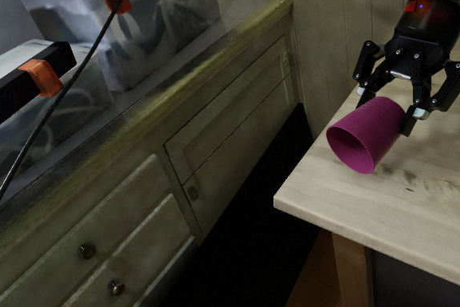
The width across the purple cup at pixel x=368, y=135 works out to 6.6 cm.
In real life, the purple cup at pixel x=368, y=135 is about 10.4 cm long.
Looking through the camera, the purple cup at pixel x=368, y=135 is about 44.8 cm away.
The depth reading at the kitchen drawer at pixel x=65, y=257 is 70.7 cm.
